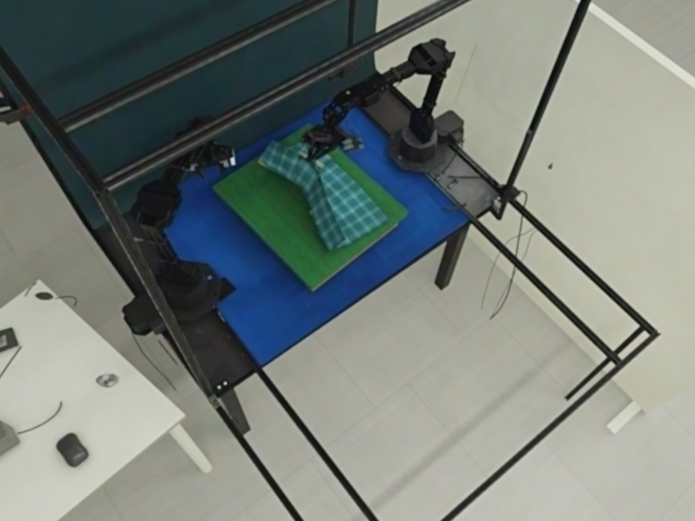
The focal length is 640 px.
Q1. What depth would a depth sensor at the camera report for the board at x=282, y=232? A rough figure will do.
A1. 2.0 m.

Q2. At what distance from the camera does the computer mouse at x=74, y=444 appear? A rough figure will do.
A2. 1.7 m.

Q3. In this photo, does pixel x=332, y=154 lie less than 1.4 m from the point the shot was taken from? Reply YES or NO.
A3. NO.

Q4. What distance separates pixel x=8, y=111 from the camera? A rough figure will do.
A4. 1.6 m.

Q5. What is the true 3D distance from pixel x=343, y=104 to the computer mouse at x=74, y=444? A rough figure will do.
A5. 1.2 m.

Q6. Is it pixel x=253, y=165 or pixel x=200, y=11 that's farther from the camera?
A6. Pixel x=253, y=165.

Q7. Please give distance of the board at x=282, y=232 from pixel x=253, y=165. A rough figure will do.
A7. 0.3 m.

Q8. Camera-to-pixel x=387, y=221 range? A rough figure will do.
A8. 2.0 m.

